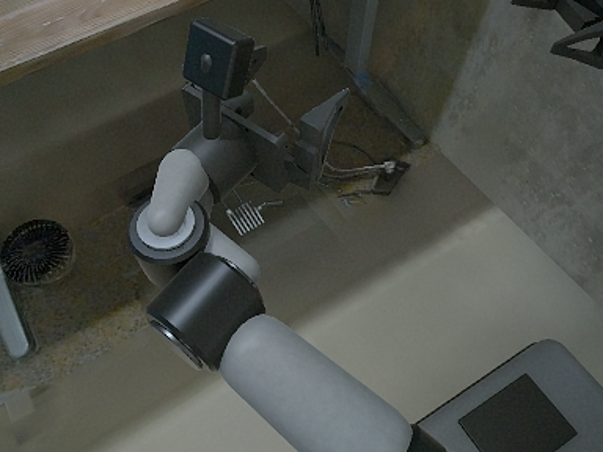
the black power supply at x=379, y=184 z distance from camera (metres): 1.64
the dark round ribbed disc at x=22, y=261 distance to camera (metres): 1.40
the surface at x=333, y=248 distance to camera (metres): 1.54
range the surface at x=47, y=284 to the dark round ribbed disc at x=22, y=261 (metres): 0.10
viewer distance to the surface at x=588, y=225 (metres): 1.36
estimated depth of the surface at x=349, y=170 (metres): 1.62
